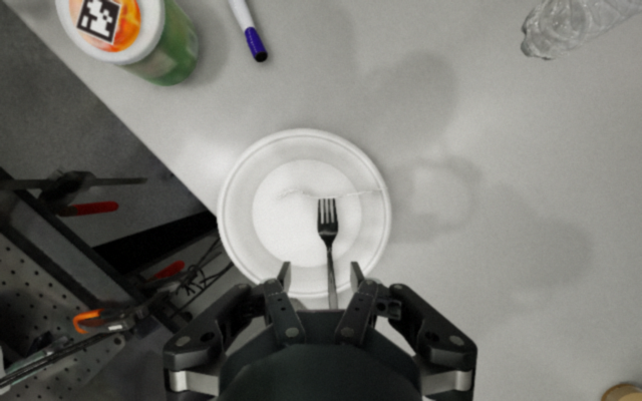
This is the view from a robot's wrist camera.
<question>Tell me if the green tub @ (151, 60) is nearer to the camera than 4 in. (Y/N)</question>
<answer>N.</answer>
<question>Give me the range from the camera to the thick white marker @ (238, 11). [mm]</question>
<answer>236 mm.</answer>
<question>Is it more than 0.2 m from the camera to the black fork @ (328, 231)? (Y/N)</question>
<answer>Y.</answer>
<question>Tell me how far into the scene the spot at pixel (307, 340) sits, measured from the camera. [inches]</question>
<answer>3.7 in.</answer>
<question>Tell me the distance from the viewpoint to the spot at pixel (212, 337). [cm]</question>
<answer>9.6 cm.</answer>
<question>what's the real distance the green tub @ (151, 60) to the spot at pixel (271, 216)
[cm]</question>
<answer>21.6 cm.</answer>
